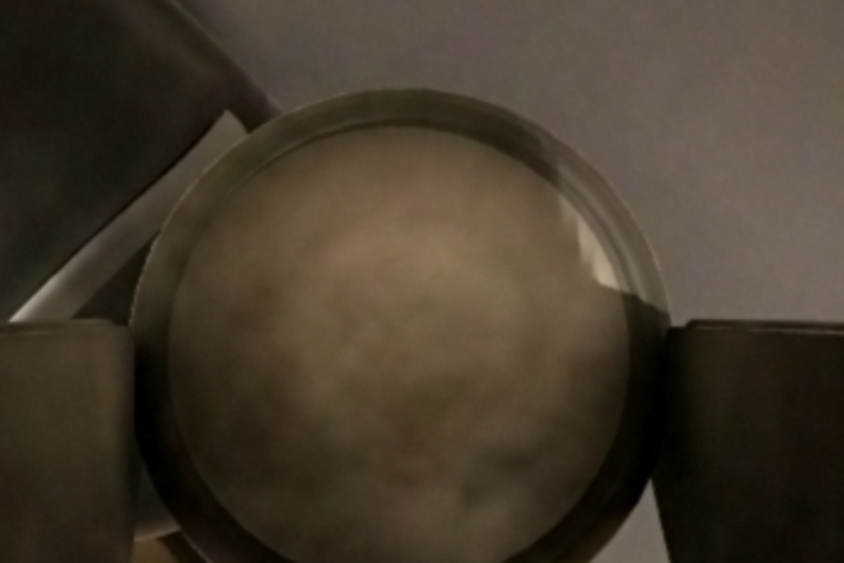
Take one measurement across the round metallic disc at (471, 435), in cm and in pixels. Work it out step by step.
Physical span ≈ 3.4 cm
Edge pixels: (137, 435), (665, 435)
Span in pixels = 665 − 137 = 528 px
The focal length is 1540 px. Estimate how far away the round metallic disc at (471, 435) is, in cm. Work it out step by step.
Distance from the camera = focal length × physical span ÷ span in pixels = 1540 × 3.4 ÷ 528 = 9.9 cm
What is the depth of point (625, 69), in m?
0.172
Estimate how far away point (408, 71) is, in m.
0.173
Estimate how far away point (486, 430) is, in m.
0.096
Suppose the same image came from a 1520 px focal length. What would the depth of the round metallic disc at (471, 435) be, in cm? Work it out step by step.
Distance from the camera = focal length × physical span ÷ span in pixels = 1520 × 3.4 ÷ 528 = 9.8 cm
